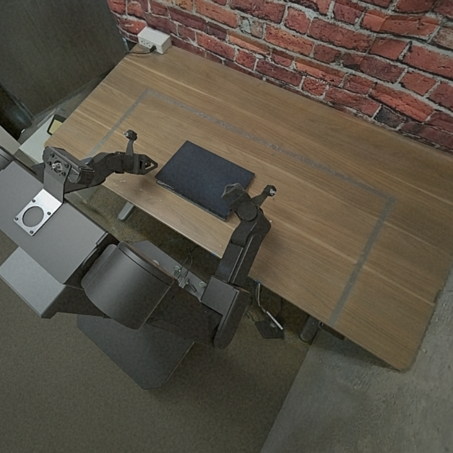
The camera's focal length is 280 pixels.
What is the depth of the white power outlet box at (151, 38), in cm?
126.4
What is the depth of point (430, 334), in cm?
80.1
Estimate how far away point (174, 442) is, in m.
1.509
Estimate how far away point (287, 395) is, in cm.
152.1
